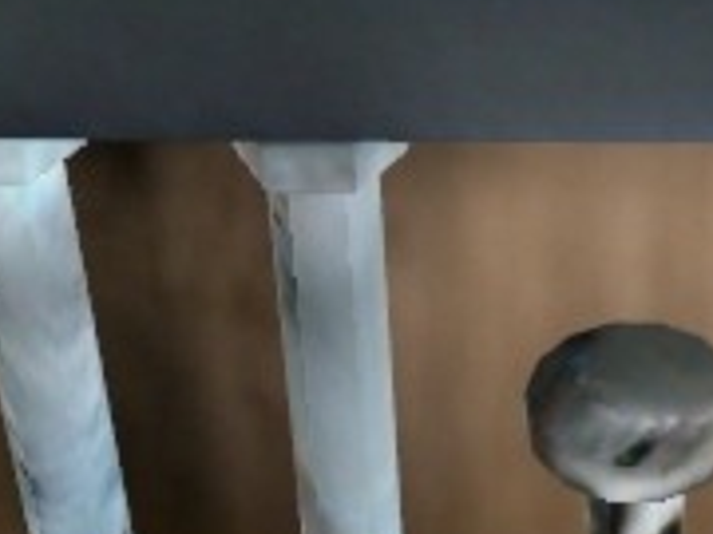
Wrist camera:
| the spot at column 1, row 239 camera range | 150 mm |
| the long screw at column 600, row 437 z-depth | 124 mm |
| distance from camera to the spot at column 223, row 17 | 133 mm |
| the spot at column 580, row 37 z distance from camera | 131 mm |
